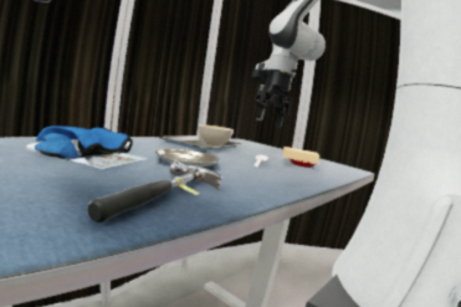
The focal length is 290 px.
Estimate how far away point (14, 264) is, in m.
0.179
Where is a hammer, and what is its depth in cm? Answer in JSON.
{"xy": [107, 209], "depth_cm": 27.3}
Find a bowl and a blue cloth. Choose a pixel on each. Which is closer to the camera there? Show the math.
Bowl: at (219, 139), depth ≈ 93.2 cm
Blue cloth: at (57, 136), depth ≈ 55.6 cm
Compare the depths: 55.6 < 93.2
Closer to the camera: blue cloth
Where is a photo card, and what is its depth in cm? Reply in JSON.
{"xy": [93, 159], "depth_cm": 52.9}
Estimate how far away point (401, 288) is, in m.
0.118
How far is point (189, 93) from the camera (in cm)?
127.3
